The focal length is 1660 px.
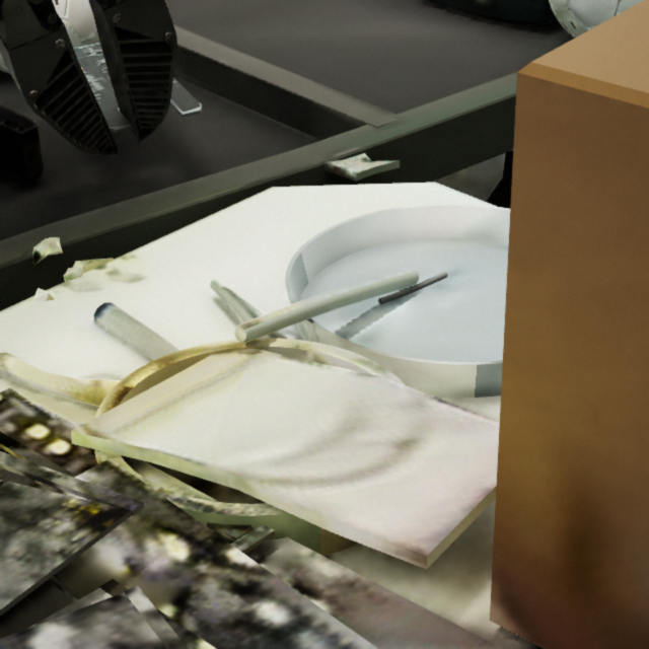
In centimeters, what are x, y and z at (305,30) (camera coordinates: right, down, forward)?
(-0.9, -14.4, 81.7)

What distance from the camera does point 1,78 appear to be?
2.509ft

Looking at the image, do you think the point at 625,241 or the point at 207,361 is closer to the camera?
the point at 625,241

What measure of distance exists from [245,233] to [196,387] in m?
0.131

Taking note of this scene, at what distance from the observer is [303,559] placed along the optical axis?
0.404m

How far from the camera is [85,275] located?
551mm

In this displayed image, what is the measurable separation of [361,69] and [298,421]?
361mm

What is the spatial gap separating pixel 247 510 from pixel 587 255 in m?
0.122

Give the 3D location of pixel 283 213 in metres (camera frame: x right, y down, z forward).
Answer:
(-0.015, -0.039, 0.592)

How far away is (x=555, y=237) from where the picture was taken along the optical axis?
33.6cm

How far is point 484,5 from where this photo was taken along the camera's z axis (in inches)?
32.23

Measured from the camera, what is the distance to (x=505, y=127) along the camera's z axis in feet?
2.267

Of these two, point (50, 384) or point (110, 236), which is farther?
point (110, 236)

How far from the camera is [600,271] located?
0.331 meters

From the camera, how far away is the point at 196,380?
0.461 m

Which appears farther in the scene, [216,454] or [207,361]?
[207,361]
